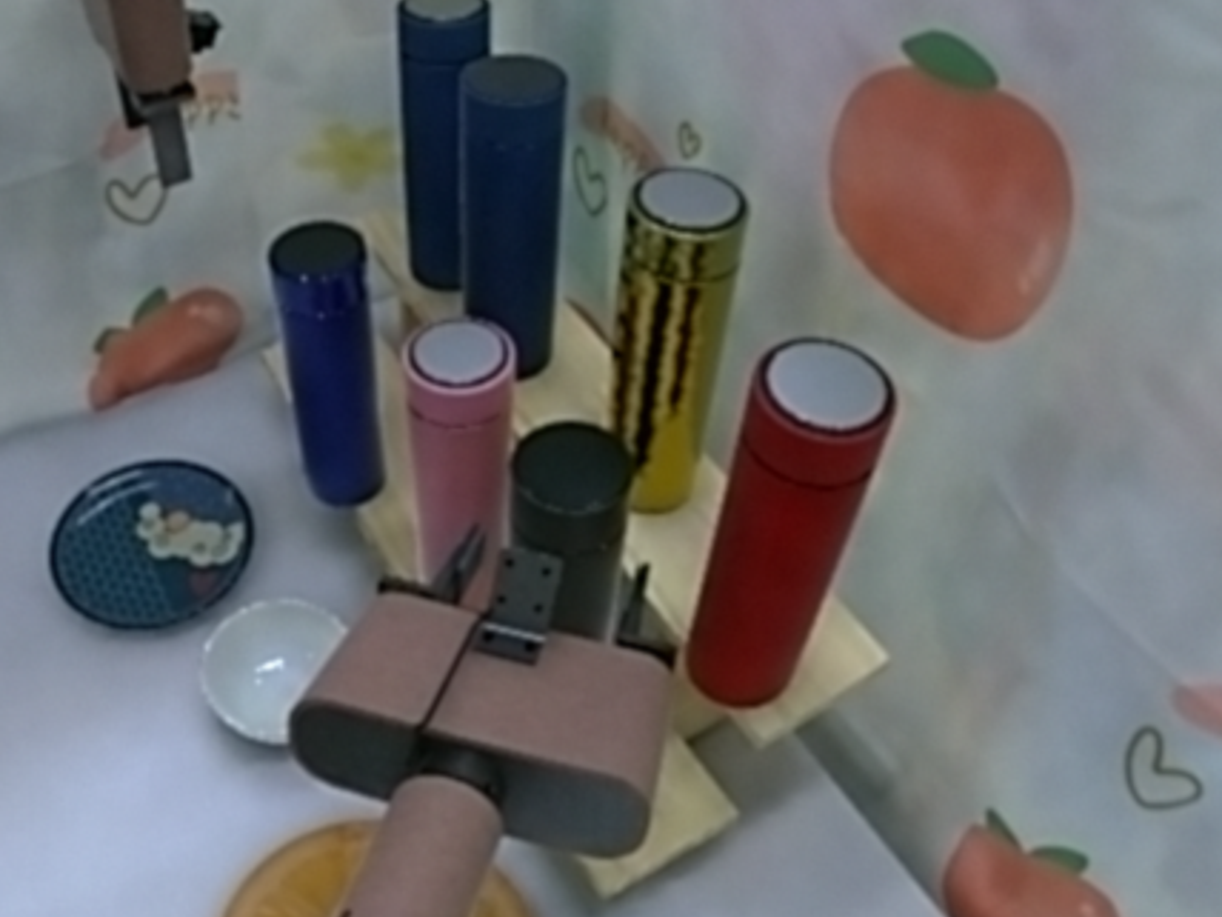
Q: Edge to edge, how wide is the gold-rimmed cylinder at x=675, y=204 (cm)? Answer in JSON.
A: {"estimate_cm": 6.1}
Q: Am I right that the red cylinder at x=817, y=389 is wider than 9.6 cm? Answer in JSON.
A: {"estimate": false}
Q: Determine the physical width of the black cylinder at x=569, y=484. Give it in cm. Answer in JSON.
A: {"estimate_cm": 6.2}
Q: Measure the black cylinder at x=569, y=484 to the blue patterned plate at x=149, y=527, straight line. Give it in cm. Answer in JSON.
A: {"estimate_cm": 47.2}
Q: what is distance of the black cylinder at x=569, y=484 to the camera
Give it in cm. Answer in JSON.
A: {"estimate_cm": 55.5}
